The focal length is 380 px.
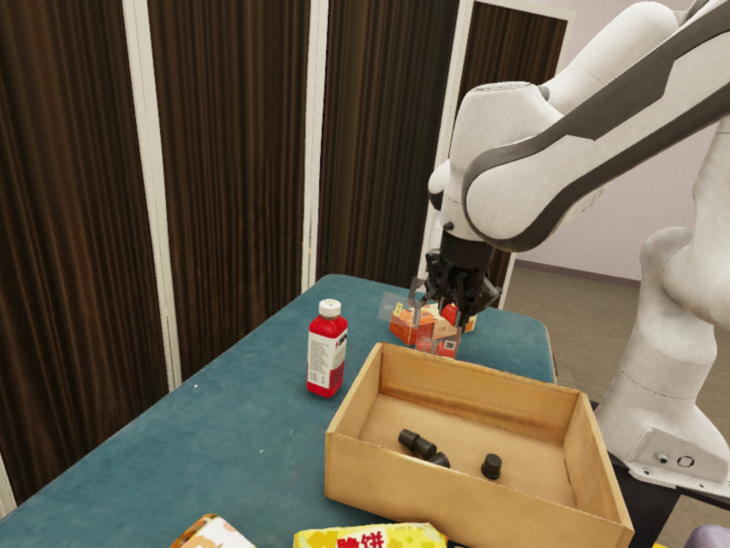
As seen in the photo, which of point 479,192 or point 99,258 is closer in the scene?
point 479,192

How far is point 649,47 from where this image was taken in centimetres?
52.4

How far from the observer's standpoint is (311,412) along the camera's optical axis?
0.700 m

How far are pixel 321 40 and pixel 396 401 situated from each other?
112.7 cm

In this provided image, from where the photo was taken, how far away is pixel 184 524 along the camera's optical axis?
49.2cm

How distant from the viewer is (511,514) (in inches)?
18.08

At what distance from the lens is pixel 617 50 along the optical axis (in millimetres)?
538

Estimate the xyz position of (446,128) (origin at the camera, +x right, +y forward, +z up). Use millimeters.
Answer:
(345, 1615, 615)

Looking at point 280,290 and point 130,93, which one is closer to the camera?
point 130,93

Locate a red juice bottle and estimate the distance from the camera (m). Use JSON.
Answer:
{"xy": [332, 359], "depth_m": 0.703}

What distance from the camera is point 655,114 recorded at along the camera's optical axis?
9.88 inches

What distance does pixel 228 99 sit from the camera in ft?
3.556

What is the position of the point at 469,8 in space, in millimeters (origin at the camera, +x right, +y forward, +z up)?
(401, 1461, 1020)

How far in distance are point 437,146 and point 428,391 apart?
120.3 centimetres

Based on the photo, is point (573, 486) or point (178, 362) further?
point (178, 362)

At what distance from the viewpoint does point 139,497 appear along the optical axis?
1.706 feet

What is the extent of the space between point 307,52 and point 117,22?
545mm

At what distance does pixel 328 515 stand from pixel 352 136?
122.1cm
